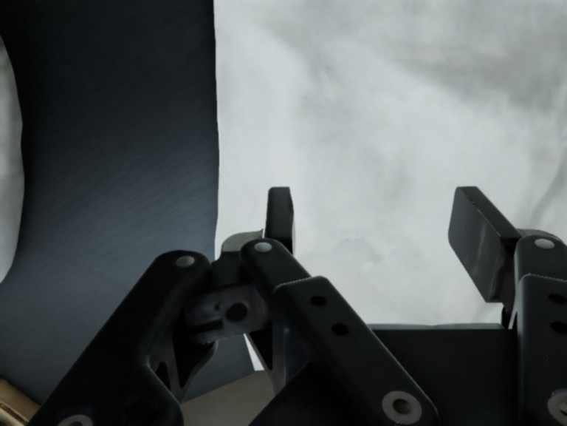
### Which has the larger depth value, the spot at pixel <49, 254> or the spot at pixel <177, 345>?
A) the spot at pixel <49, 254> B) the spot at pixel <177, 345>
A)

### depth of the spot at pixel <132, 351>
A) 4.2 centimeters B) 8.8 centimeters C) 18.3 centimeters D) 2.0 centimeters
B)

### I need to know which is nearer the camera, the spot at pixel <1, 58> or the spot at pixel <364, 299>.
A) the spot at pixel <364, 299> B) the spot at pixel <1, 58>
B)

### which is nearer, the spot at pixel <349, 83> or the spot at pixel <292, 223>
A) the spot at pixel <349, 83> B) the spot at pixel <292, 223>
B)

### I want to know how far the spot at pixel <292, 223> is from the spot at pixel <49, 254>.
A) 54.2 centimeters B) 114.0 centimeters C) 25.8 centimeters D) 239.6 centimeters
C)

